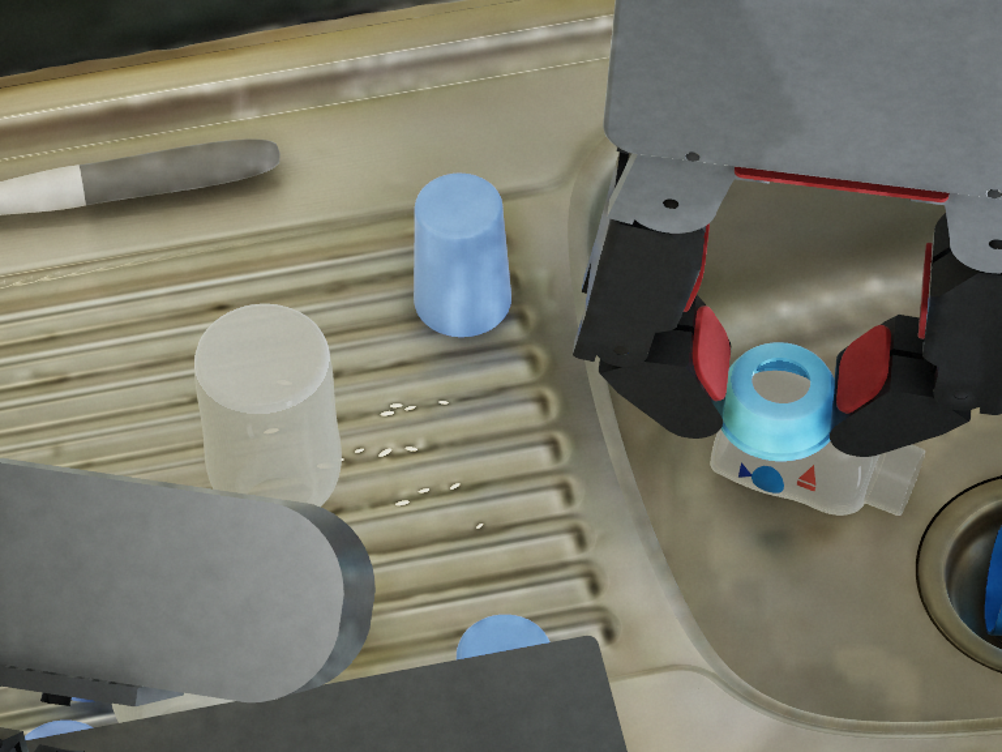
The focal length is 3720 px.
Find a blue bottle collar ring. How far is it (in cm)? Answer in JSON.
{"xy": [784, 428], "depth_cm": 148.0}
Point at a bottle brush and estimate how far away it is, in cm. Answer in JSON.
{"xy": [215, 158], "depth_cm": 162.9}
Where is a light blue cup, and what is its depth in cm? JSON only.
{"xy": [474, 248], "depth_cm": 154.6}
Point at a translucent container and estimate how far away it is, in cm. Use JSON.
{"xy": [274, 355], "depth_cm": 145.4}
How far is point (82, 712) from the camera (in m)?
1.482
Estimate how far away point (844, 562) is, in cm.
173.1
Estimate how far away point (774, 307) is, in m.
1.793
